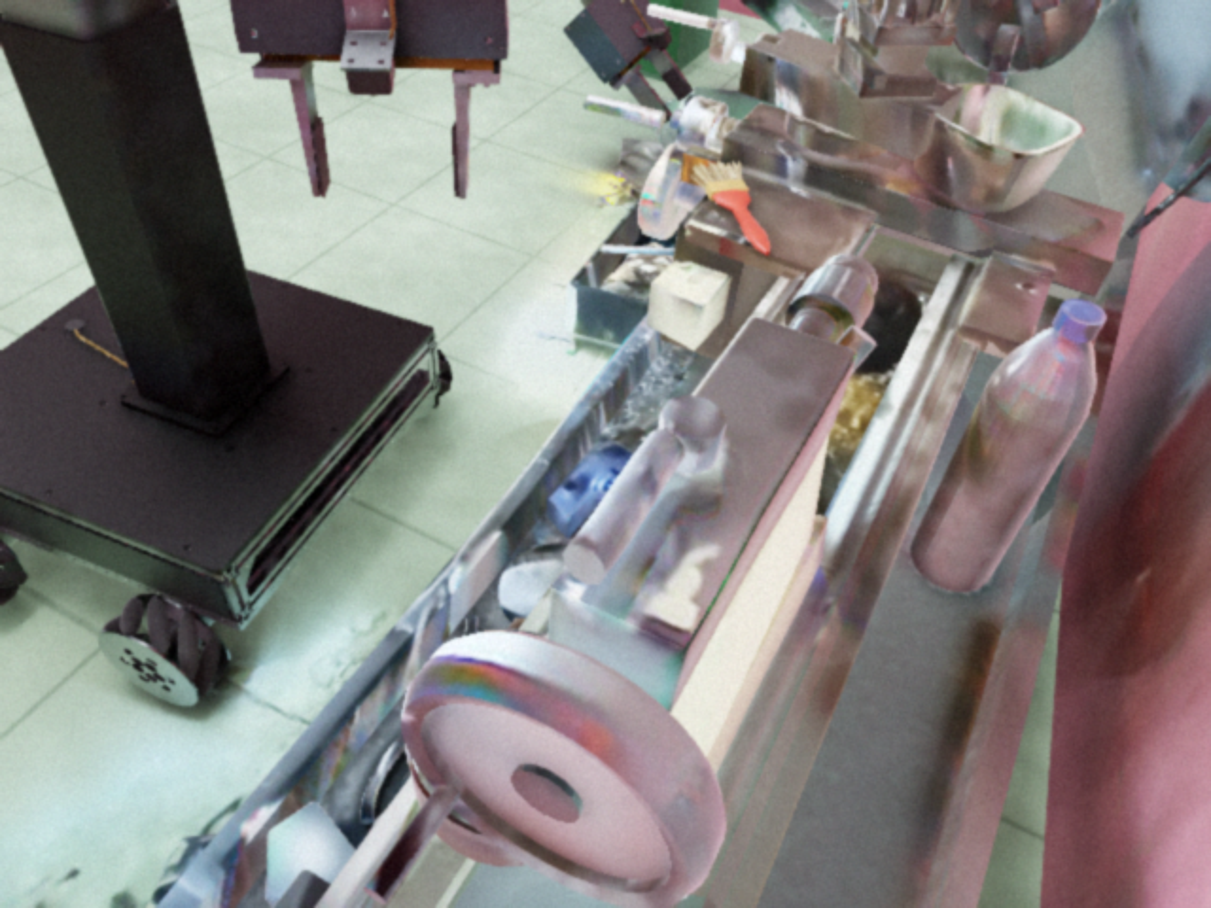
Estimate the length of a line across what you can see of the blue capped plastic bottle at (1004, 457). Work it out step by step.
Actual size ≈ 7.6 cm
Opposite edges: (963, 433), (1047, 483)
Size in the image = √((1047 - 963)² + (483 - 433)²) = 98 px
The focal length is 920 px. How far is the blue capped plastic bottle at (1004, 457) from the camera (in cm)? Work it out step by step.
Depth = focal length × actual size / size in the image = 920 × 7.6 / 98 = 71.3 cm
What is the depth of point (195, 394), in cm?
127.4
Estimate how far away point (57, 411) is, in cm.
131.9
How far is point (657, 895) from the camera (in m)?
0.319
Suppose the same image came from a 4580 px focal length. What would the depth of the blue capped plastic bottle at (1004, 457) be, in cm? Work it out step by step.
Depth = focal length × actual size / size in the image = 4580 × 7.6 / 98 = 355.2 cm
